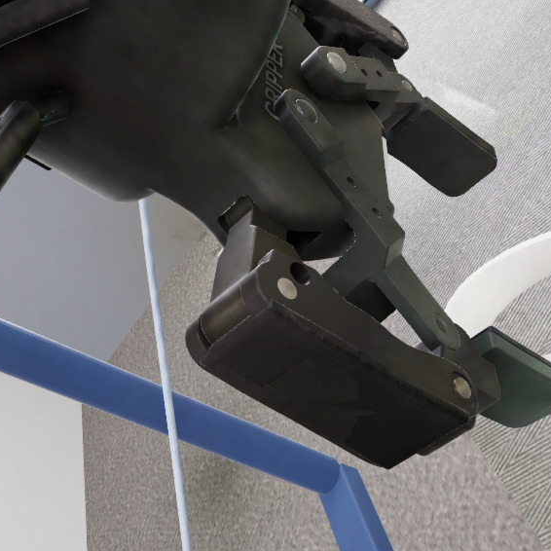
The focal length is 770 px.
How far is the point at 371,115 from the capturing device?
21.2 cm

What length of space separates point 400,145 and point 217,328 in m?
0.130

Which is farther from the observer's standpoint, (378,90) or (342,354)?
(378,90)

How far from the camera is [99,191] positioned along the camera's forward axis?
0.172 m

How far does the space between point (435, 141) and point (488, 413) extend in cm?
9.4

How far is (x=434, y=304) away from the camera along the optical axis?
182mm

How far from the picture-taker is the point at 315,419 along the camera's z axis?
16.2 cm

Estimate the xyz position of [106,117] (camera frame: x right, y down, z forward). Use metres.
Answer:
(-0.033, -0.031, 0.149)

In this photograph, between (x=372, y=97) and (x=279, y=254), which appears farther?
(x=372, y=97)

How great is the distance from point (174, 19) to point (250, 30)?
1.6 centimetres

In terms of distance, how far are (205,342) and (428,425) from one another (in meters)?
0.050

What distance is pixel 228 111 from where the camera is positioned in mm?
153

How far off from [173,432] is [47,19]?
0.304 metres

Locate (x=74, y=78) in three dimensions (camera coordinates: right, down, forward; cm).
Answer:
(-3.7, -3.7, 14.3)

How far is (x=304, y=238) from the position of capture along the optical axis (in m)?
0.180

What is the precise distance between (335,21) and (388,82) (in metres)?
0.032

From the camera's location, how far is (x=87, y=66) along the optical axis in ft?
0.465

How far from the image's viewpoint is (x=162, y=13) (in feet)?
0.463

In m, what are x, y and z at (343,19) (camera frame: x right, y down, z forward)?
(0.021, -0.079, 0.238)

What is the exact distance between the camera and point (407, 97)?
240mm

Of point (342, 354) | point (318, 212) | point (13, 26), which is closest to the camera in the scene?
point (13, 26)

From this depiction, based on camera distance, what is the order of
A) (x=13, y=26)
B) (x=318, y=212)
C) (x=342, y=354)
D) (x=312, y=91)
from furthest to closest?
(x=312, y=91) → (x=318, y=212) → (x=342, y=354) → (x=13, y=26)
